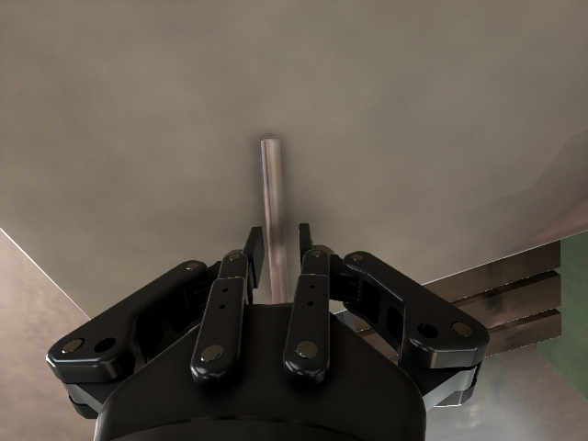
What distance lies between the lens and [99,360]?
7.5cm

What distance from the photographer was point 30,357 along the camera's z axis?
4.001ft

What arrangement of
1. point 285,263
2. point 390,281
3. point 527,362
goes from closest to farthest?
point 390,281
point 285,263
point 527,362

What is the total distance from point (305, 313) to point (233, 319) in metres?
0.023

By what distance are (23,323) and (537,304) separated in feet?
6.910

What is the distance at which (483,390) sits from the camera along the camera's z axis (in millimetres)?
1365

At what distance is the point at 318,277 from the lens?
99mm

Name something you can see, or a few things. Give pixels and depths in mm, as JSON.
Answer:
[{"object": "metal shaft", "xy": [273, 207], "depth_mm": 161}]

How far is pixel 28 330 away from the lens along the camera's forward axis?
1151mm

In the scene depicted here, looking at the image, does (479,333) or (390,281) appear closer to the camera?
(479,333)

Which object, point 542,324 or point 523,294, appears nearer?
point 523,294

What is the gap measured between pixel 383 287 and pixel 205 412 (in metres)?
0.070

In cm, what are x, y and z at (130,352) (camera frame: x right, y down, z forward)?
(-5.2, 4.1, 8.1)

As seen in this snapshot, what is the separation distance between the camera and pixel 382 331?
0.106 metres

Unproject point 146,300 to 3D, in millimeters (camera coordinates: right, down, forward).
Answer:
(-56, 30, 98)

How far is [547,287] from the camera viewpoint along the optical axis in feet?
3.043

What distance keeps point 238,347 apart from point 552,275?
126.9 centimetres

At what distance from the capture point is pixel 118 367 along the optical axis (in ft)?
0.255
